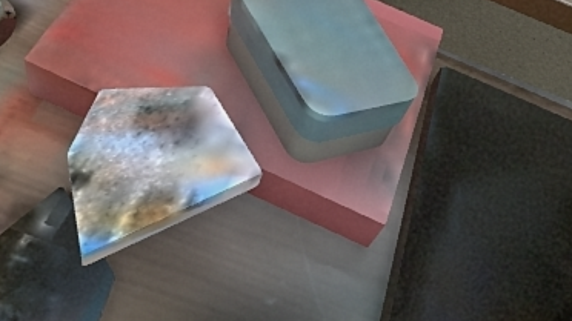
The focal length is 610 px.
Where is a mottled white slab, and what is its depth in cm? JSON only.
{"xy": [136, 169], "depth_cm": 30.5}
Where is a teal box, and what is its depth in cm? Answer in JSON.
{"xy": [297, 29], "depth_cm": 34.1}
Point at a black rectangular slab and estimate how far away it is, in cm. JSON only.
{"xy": [529, 194], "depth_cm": 39.8}
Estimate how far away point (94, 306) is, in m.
0.295
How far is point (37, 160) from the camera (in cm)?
34.0
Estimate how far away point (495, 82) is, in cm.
48.4
